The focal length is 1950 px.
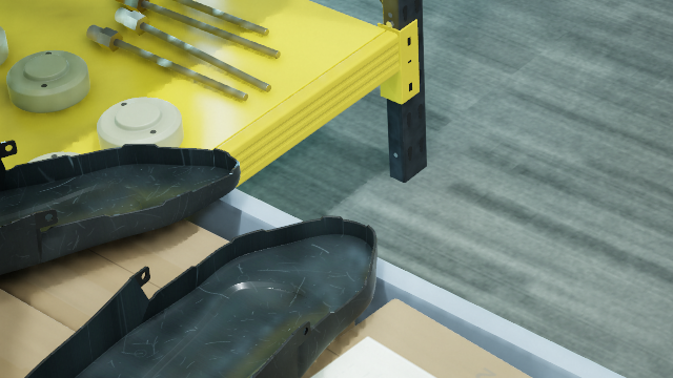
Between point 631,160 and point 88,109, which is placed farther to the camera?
point 631,160

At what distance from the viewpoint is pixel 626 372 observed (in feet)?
6.850

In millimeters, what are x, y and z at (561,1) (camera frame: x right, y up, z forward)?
(311, 260, 2694)

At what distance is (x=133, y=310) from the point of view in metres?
1.348

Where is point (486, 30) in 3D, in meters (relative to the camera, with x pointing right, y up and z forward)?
(0.204, 0.215, 2.645)

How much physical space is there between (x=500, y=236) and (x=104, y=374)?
103.2 cm

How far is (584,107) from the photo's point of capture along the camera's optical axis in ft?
8.158

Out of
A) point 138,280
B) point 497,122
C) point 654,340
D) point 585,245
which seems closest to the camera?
point 138,280

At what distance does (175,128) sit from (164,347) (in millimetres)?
760

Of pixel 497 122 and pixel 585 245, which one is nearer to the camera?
pixel 585 245

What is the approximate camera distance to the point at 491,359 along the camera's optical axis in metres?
1.328

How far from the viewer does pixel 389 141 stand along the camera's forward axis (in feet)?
7.745

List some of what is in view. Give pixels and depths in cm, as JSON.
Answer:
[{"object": "black housing", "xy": [68, 206], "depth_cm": 149.5}, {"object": "round grey disc", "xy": [35, 89], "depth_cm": 215.5}, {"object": "long steel bolt", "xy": [265, 33], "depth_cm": 226.1}]

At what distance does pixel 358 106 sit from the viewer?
2520mm

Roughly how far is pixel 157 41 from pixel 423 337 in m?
1.002

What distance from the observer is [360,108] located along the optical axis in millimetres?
2516

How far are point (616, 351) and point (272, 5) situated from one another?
0.587 metres

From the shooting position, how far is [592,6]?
8.785ft
